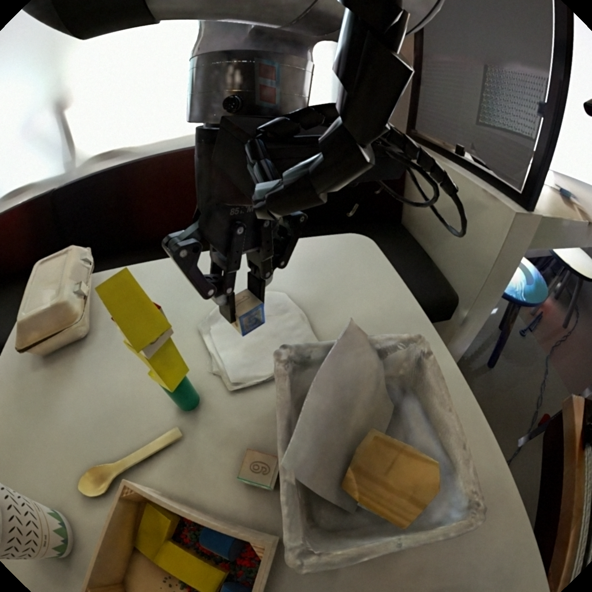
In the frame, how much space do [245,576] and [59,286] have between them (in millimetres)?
448

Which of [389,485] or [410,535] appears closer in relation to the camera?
[410,535]

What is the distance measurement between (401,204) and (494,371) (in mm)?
903

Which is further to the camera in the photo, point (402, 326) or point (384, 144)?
point (402, 326)

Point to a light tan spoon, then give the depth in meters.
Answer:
(96, 483), 0.191 meters

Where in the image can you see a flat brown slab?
(378,477)

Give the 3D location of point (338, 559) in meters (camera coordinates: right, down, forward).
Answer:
(0.025, 0.156, 0.107)

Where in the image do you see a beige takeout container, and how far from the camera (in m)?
[62, 301], 0.293 m

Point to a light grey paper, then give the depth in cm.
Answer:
(324, 426), 18.6 cm

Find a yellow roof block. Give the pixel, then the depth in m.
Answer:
(134,315), 0.156 m

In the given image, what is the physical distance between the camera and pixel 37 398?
9.88 inches

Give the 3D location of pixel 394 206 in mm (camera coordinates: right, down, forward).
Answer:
(410, -371, 1051)

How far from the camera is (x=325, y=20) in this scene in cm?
6.7

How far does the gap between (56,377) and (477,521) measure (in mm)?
505

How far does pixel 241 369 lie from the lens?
0.30 meters

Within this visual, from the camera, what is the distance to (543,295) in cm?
80.1

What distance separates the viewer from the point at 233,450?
0.24 meters

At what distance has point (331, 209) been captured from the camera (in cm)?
102.6

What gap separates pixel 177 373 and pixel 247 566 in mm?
189

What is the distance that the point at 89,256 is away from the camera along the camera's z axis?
0.40 metres

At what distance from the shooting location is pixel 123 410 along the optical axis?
261 mm

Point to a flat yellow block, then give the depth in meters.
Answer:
[185,562], 0.137 meters

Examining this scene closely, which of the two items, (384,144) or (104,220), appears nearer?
(384,144)
